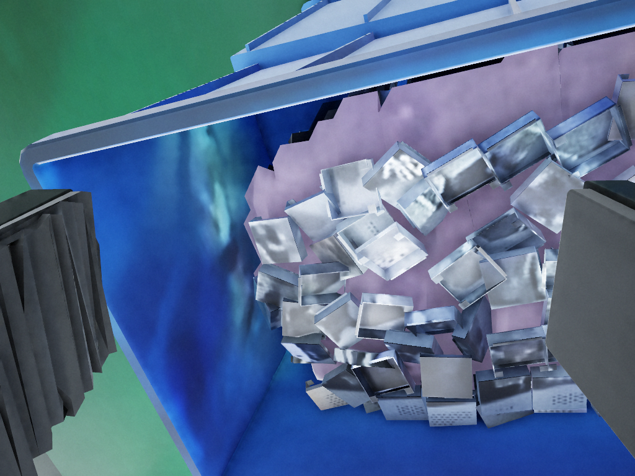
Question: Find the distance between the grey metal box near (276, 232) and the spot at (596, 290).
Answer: about 38.7 cm

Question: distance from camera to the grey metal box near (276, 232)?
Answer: about 44.9 cm

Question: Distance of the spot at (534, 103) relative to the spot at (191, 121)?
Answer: about 24.3 cm

